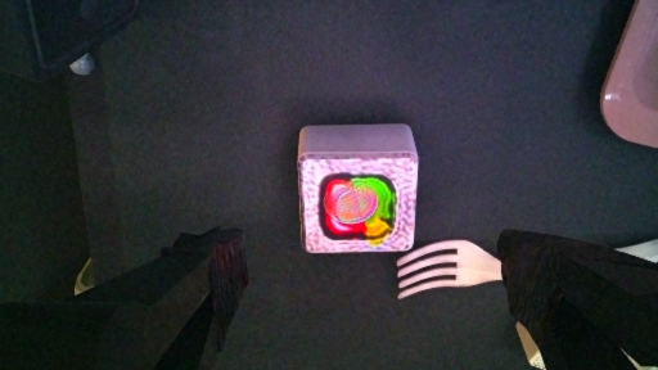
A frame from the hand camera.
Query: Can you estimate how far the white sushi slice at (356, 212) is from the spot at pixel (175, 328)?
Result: My estimate is 3.7 in.
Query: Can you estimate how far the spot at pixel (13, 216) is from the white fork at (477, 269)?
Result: My estimate is 16.3 in.
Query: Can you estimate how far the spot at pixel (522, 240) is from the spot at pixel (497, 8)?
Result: My estimate is 3.0 in.
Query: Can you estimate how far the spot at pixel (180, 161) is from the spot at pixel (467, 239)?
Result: My estimate is 4.3 in.
